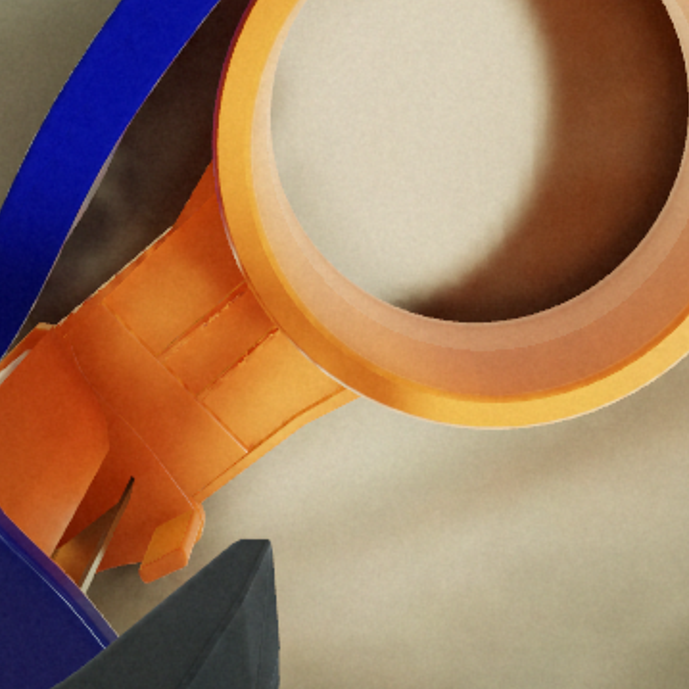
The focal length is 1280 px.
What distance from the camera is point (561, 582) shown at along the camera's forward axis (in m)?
0.211

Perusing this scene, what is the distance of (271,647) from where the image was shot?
10.6cm

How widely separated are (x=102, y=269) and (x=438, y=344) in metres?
0.056

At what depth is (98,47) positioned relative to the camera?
139mm

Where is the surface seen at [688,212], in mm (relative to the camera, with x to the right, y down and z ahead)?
(49, -19, 180)

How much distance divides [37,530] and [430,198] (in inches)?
3.08

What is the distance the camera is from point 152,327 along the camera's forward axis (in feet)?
0.670

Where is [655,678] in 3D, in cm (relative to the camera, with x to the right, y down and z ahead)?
(5.4, 5.8, 21.8)

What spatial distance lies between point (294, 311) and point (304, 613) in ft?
0.234

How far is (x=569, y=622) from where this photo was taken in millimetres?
214

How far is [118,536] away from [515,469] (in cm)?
6.7

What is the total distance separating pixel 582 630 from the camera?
214 millimetres

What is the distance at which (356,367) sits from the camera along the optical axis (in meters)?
0.164

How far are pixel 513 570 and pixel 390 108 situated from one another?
3.08 inches

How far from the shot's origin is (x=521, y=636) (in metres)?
0.215

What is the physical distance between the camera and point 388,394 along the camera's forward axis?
165mm

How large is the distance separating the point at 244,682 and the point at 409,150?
121mm

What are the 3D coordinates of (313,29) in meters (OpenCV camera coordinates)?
(-0.004, -0.047, 0.193)
